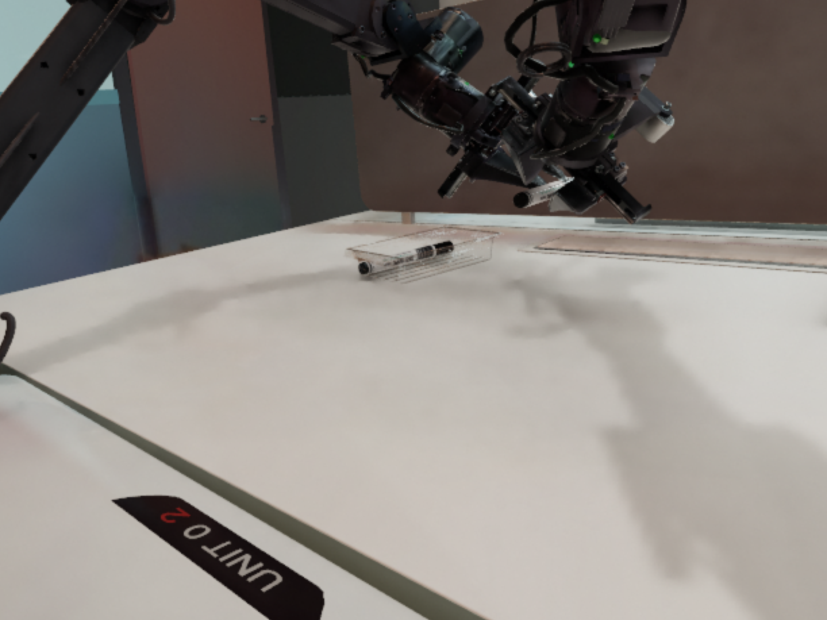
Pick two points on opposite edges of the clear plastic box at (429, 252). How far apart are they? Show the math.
Physical span: about 17.7 cm
Opposite edges: (361, 268), (505, 235)
Span in pixels = sqrt((505 - 361)^2 + (268 - 235)^2) = 148 px
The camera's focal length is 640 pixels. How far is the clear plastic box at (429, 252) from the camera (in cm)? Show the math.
Depth = focal length * physical span / span in pixels = 640 * 17.7 / 148 = 76.5 cm
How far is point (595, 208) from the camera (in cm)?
88.7
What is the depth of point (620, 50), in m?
0.434
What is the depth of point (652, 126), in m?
0.569
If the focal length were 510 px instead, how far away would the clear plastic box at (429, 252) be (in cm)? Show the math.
Depth = focal length * physical span / span in pixels = 510 * 17.7 / 148 = 61.0 cm
